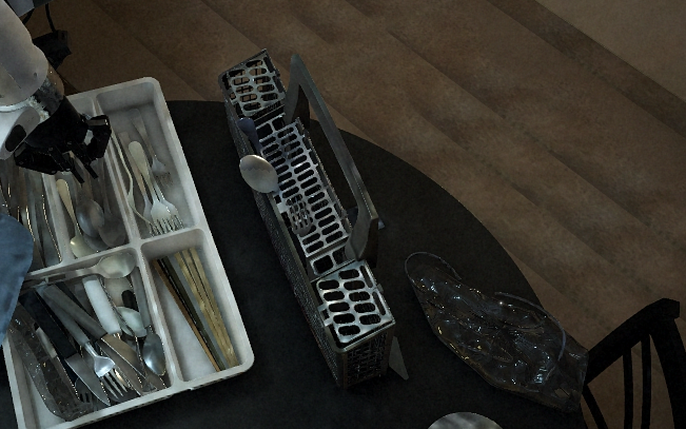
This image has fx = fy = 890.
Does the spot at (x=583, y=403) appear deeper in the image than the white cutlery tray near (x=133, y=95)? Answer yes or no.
yes
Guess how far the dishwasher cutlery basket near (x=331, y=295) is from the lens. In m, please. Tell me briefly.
Somewhere near 1.13 metres.
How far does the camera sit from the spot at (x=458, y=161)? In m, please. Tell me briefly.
2.24 metres from the camera.
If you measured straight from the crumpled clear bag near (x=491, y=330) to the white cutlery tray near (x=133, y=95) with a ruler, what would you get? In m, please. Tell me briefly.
Just about 0.64 metres.
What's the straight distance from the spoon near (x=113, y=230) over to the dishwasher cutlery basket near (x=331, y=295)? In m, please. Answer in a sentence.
It comes to 0.34 metres.
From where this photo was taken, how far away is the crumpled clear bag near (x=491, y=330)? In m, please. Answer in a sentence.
I'd say 1.16 metres.
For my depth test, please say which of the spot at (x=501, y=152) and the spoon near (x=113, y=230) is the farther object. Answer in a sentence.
The spot at (x=501, y=152) is further.
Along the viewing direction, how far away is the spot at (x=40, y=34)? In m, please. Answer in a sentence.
The camera is 2.40 metres from the spot at (x=40, y=34).
